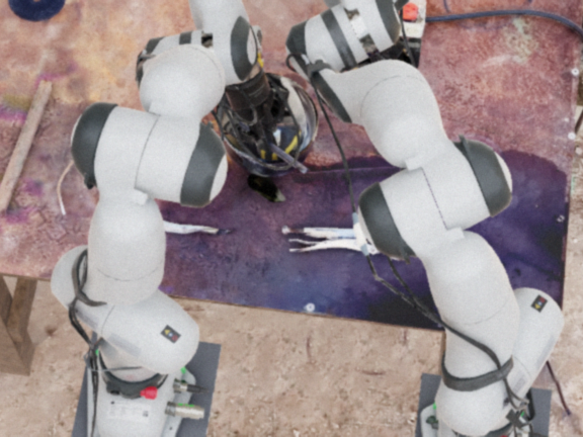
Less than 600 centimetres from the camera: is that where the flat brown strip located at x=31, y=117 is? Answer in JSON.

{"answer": true}

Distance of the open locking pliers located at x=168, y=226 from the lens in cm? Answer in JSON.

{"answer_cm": 280}

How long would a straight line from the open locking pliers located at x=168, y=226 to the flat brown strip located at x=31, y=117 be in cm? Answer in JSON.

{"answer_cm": 34}

